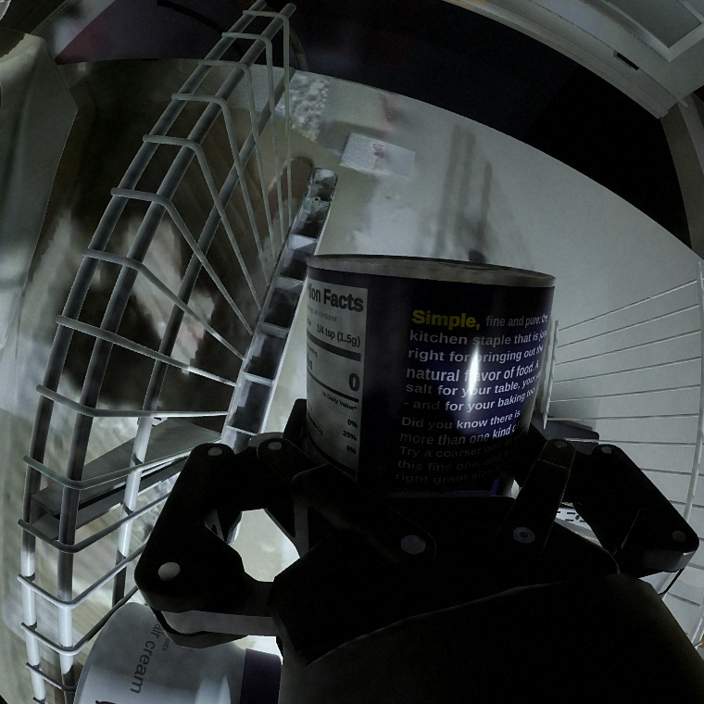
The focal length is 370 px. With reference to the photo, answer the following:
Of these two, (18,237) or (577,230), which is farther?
(577,230)

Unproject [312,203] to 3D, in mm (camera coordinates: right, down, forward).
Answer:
(-43, -164, 382)

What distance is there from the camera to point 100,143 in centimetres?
43.9

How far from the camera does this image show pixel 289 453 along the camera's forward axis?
10.7cm

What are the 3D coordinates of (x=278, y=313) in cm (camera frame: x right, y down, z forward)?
(-7.6, -4.0, 37.3)

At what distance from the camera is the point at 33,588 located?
0.078 metres

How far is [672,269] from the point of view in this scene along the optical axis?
0.551 m

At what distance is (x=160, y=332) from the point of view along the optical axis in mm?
412

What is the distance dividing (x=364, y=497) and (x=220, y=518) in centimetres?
5.4

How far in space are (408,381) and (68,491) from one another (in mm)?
115

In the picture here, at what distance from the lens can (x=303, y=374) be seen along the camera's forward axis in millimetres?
427

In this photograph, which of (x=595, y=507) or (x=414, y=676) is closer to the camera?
(x=414, y=676)

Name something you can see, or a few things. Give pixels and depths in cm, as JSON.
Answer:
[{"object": "long narrow strip", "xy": [247, 391], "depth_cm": 34.9}]

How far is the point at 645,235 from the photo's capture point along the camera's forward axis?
55.0 centimetres

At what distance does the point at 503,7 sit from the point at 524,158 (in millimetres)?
792

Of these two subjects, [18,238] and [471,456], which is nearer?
[471,456]

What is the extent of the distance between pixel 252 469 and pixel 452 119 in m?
0.628

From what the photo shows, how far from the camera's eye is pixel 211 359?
416 millimetres
